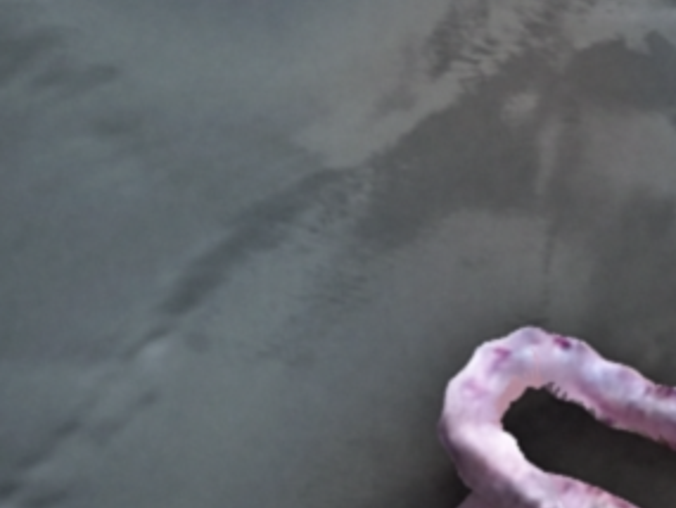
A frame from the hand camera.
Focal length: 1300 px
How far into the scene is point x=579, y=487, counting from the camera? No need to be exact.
16 cm
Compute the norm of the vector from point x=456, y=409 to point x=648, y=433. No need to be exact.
3 cm
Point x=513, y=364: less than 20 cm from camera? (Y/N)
Y
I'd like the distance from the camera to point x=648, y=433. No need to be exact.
17 cm
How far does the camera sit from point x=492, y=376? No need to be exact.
17 cm
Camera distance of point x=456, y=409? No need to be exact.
16 cm
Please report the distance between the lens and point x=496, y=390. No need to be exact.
17 cm
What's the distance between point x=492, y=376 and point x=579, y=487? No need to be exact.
2 cm
